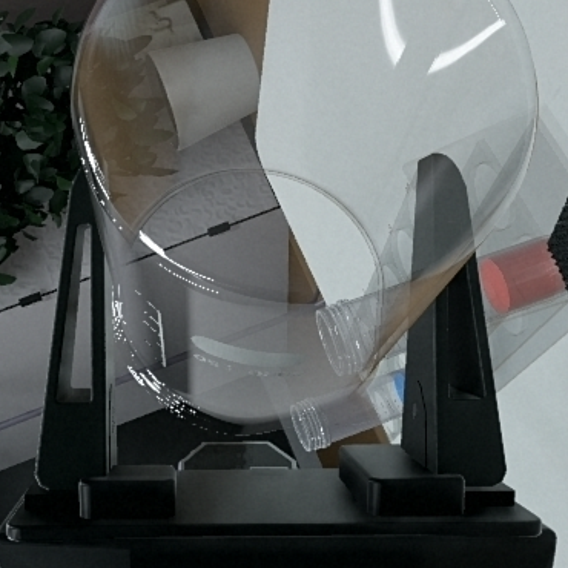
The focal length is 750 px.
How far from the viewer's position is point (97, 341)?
0.16 metres

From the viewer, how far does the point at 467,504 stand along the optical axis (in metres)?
0.17

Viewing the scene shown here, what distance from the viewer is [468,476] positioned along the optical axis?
0.17 metres

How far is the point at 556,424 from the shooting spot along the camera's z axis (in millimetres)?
423

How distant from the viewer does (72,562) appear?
14.6 centimetres

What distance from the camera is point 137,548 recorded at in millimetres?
146

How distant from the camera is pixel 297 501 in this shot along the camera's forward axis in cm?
16.9

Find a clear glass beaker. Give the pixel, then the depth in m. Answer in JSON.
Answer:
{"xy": [258, 149], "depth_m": 0.109}

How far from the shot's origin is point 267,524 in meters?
0.15

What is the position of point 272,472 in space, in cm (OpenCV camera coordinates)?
(-0.3, 4.9, 19.4)
